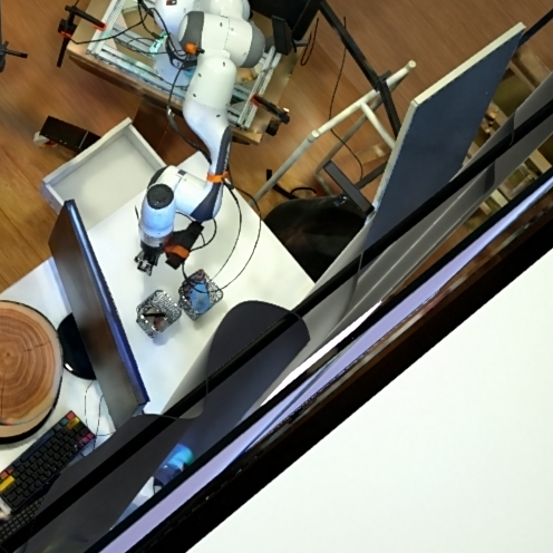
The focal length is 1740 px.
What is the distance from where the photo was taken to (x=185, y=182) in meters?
4.369

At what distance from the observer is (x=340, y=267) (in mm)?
3174

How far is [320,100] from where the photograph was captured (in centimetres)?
592.9

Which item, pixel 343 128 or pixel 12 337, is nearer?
pixel 12 337

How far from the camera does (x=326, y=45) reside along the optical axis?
6002 mm

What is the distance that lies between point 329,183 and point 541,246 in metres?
0.767

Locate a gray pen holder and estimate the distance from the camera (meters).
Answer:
[148, 329], 4.693 meters

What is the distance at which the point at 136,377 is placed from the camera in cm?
426.5

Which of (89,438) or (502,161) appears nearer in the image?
(502,161)

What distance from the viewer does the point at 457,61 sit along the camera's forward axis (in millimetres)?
6103

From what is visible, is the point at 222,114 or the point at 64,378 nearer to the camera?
the point at 222,114

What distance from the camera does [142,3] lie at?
4.904m

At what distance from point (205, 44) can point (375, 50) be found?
1.872 meters

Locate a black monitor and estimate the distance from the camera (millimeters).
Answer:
(105, 343), 4381 millimeters

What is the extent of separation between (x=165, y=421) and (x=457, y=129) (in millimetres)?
2001

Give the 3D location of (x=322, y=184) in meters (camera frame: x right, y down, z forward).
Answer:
(0.155, -0.307, 5.806)

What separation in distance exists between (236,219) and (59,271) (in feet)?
1.887

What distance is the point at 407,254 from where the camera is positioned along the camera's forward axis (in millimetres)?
3563

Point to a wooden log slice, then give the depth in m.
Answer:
(10, 372), 4.556 m

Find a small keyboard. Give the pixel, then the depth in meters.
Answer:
(36,476), 4.524 meters

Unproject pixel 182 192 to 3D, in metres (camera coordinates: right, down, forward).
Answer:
(-0.236, -0.211, 4.363)
